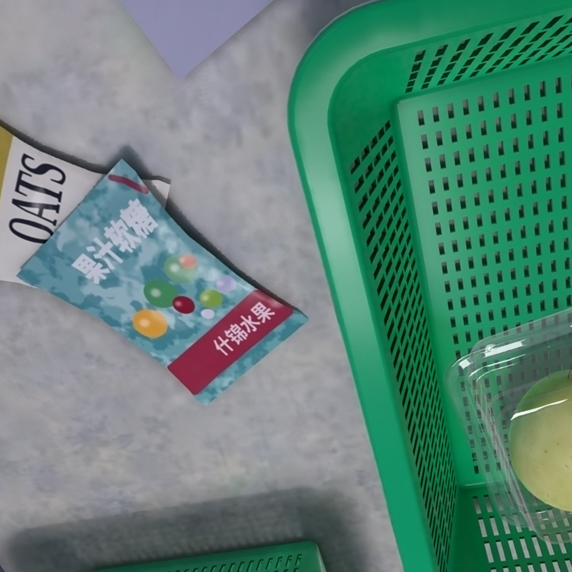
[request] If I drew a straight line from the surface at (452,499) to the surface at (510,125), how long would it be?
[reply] ~22.4 cm
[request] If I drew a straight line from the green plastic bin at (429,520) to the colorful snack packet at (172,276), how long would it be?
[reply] ~18.4 cm
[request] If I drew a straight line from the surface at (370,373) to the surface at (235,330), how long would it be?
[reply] ~12.4 cm
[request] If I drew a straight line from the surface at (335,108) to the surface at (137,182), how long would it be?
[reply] ~13.7 cm
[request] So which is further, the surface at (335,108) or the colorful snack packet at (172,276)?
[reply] the colorful snack packet at (172,276)
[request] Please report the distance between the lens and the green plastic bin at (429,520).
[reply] ~28.2 cm
